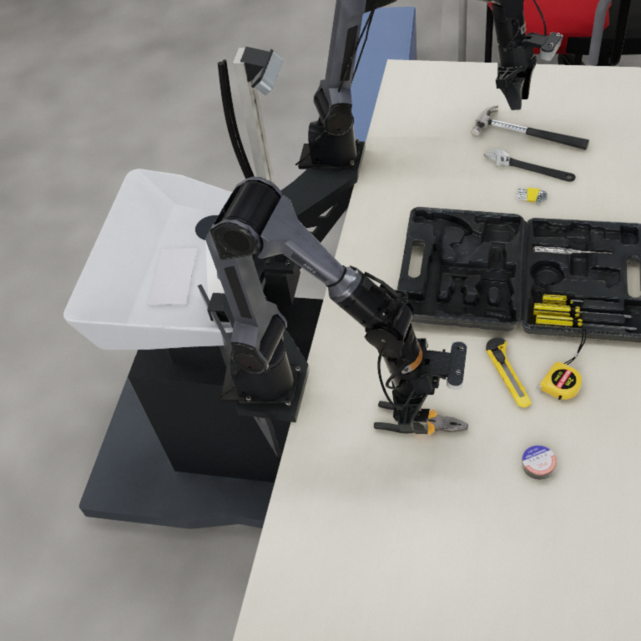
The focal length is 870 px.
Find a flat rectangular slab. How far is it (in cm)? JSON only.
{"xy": [182, 265], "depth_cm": 174.6}
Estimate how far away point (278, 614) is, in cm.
125.9
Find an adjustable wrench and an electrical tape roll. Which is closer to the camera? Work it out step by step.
Adjustable wrench: at (497, 157), depth ≈ 179.3 cm
Electrical tape roll: at (541, 464), depth ≈ 134.2 cm
Comparison: 134.2 < 179.3
Closer to the camera: electrical tape roll
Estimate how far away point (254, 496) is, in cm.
214.3
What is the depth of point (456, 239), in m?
1.635
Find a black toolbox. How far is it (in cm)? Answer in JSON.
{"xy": [470, 254], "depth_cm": 161.9}
